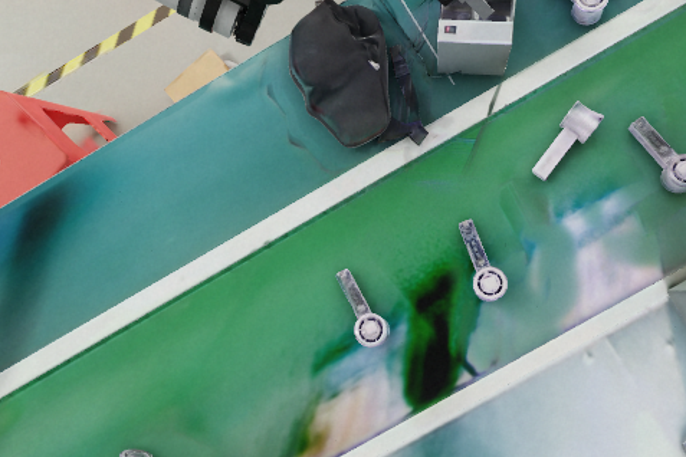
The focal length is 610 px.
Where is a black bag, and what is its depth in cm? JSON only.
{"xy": [331, 88], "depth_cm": 110.7}
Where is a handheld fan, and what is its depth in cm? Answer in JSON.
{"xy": [578, 124], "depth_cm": 106.4}
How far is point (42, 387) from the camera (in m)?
1.19
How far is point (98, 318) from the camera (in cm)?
117.9
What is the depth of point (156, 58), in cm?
200.0
